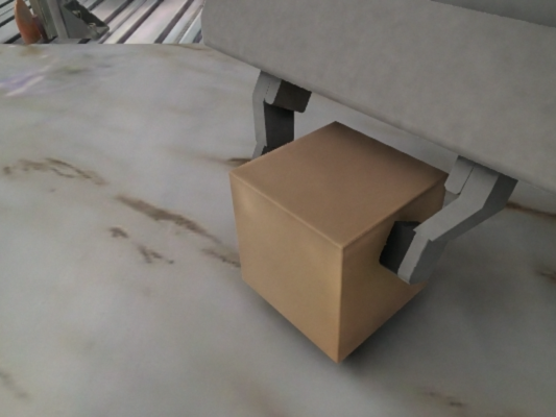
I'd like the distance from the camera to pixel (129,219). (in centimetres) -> Estimated at 26.7 cm.
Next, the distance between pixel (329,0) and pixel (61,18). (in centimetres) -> The distance is about 42.4 cm.
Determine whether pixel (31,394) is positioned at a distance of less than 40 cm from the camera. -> Yes
